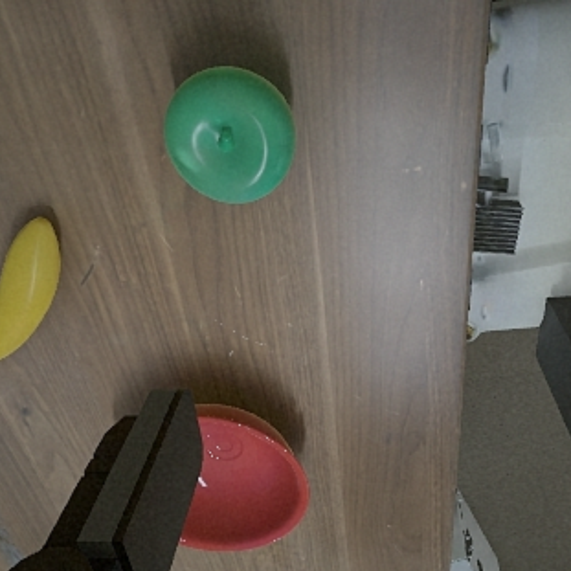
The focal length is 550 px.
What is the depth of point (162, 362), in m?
0.444
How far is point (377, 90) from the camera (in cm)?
33.0
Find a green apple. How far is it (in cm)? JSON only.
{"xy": [250, 144], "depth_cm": 28.1}
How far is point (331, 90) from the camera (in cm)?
33.1
